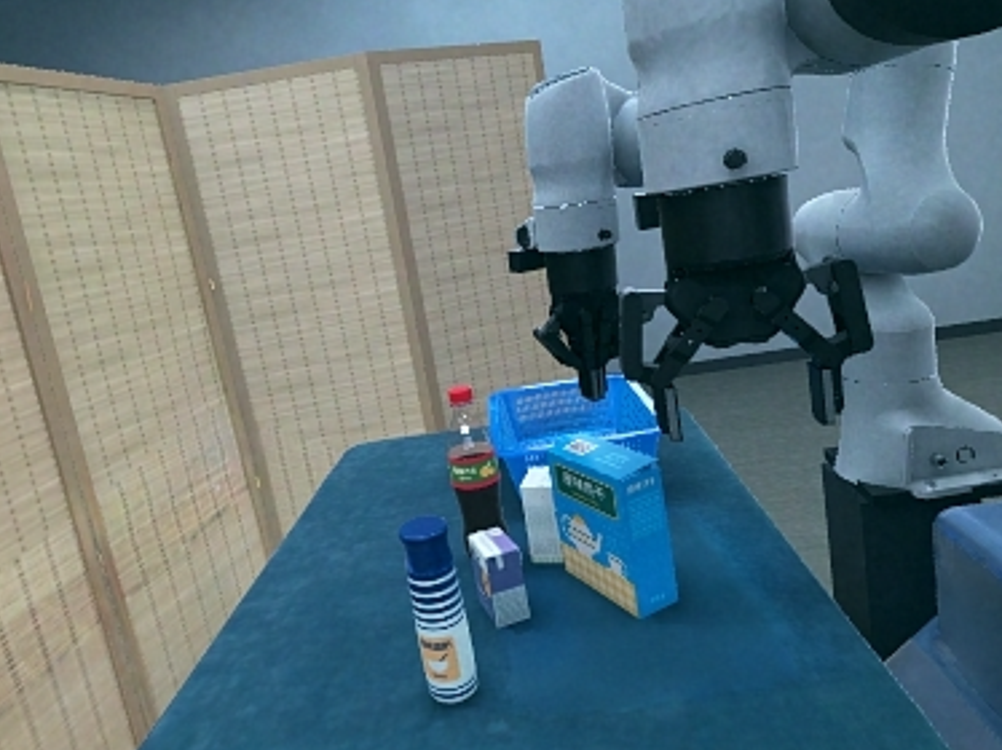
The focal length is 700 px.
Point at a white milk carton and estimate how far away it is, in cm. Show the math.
Location: (537, 531)
Endpoints: (532, 468), (548, 561)
Size in pixels = √((548 − 532)² + (561 − 468)²) = 94 px
Physical size ≈ 11.9 cm
Distance = focal length × physical size ÷ size in pixels = 700 × 11.9 ÷ 94 = 88.6 cm
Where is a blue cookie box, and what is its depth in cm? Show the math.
Location: (585, 472)
Endpoints: (599, 439), (626, 610)
Size in pixels = √((626 − 599)² + (610 − 439)²) = 173 px
Physical size ≈ 18.8 cm
Distance = focal length × physical size ÷ size in pixels = 700 × 18.8 ÷ 173 = 76.1 cm
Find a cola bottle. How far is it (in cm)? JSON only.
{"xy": [470, 440], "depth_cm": 88.4}
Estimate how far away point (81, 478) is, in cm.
140.6
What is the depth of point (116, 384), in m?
1.529
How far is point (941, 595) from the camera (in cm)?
81.8
